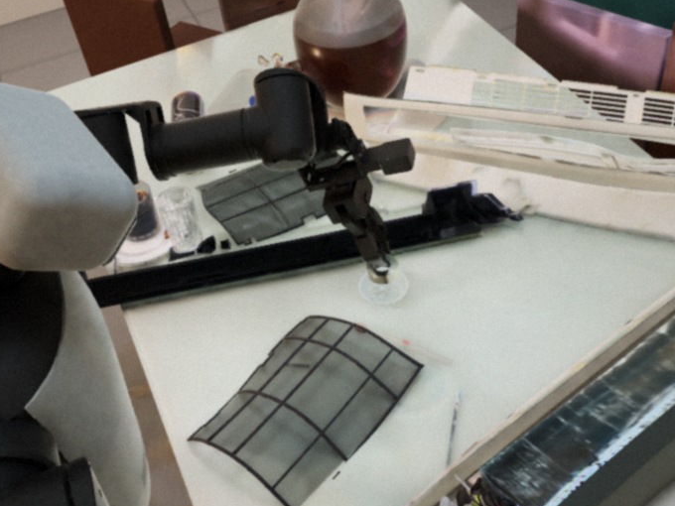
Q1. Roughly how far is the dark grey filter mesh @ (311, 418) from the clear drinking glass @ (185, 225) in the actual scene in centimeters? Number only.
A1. 45

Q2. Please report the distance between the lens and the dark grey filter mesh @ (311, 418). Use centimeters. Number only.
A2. 120

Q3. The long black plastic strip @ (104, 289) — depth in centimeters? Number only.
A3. 145

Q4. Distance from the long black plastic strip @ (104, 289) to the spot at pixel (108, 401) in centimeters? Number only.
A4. 78

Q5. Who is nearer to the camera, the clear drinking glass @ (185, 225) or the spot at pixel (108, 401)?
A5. spot at pixel (108, 401)

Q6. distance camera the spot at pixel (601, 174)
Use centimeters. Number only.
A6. 136

